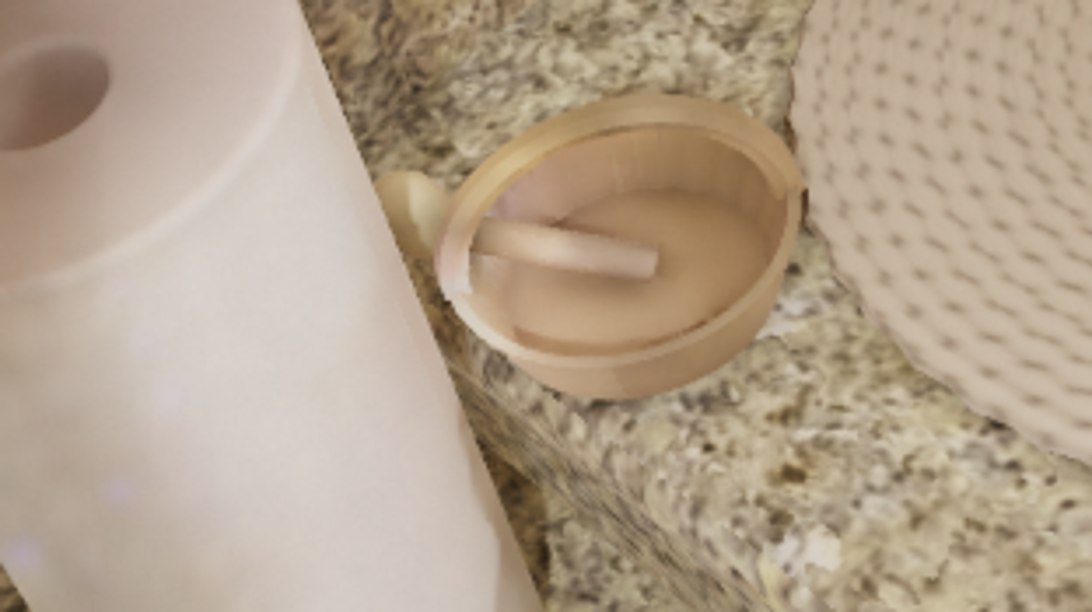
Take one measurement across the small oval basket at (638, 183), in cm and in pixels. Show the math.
Physical size ~ 10.2 cm
Edge pixels: (509, 359), (752, 117)
Apparent size = sqrt((752 - 509)**2 + (359 - 117)**2) = 343 px
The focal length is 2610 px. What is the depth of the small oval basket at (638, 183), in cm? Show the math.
Distance from the camera = focal length * physical size / apparent size = 2610 * 10.2 / 343 = 77.6 cm
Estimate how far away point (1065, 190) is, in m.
0.791
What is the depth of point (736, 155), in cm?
82.1
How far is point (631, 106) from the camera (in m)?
0.767
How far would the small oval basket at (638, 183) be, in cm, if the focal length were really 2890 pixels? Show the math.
Distance from the camera = focal length * physical size / apparent size = 2890 * 10.2 / 343 = 85.9 cm
